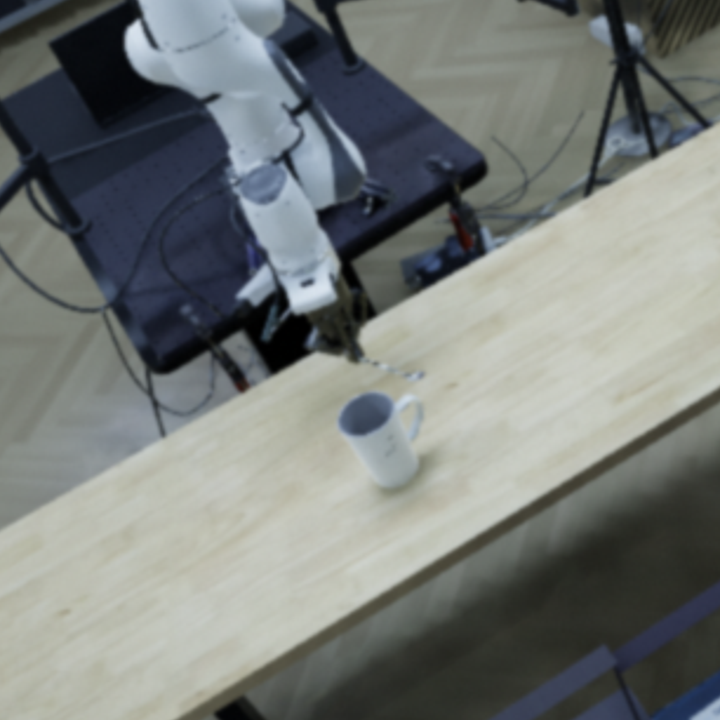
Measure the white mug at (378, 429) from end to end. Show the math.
Physical span ~ 12.4 cm
Edge pixels: (374, 478), (382, 393)
Apparent span = sqrt((382 - 374)**2 + (478 - 393)**2) = 85 px
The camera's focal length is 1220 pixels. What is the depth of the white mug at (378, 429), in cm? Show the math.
Depth = focal length * physical span / apparent span = 1220 * 12.4 / 85 = 178.0 cm
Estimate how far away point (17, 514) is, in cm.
294.8
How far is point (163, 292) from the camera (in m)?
2.128
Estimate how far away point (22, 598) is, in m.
1.815
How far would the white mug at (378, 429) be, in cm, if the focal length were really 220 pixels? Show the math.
Depth = focal length * physical span / apparent span = 220 * 12.4 / 85 = 32.1 cm
